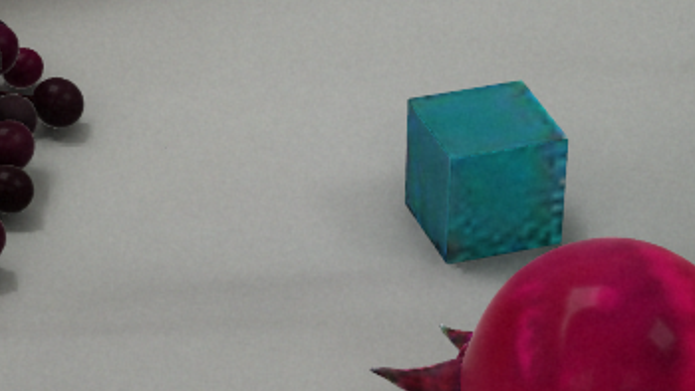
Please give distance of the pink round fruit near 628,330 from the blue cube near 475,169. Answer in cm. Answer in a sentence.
The segment joining the pink round fruit near 628,330 and the blue cube near 475,169 has a length of 15.8 centimeters.
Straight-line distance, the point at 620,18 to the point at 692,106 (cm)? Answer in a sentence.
distance from the point at 620,18 to the point at 692,106 is roughly 6.8 centimeters
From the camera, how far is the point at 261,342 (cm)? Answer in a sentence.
From the viewpoint of this photo, the point at 261,342 is 96.0 centimeters away.
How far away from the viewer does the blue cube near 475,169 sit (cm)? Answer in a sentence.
From where the picture was taken, the blue cube near 475,169 is about 98.4 centimeters away.
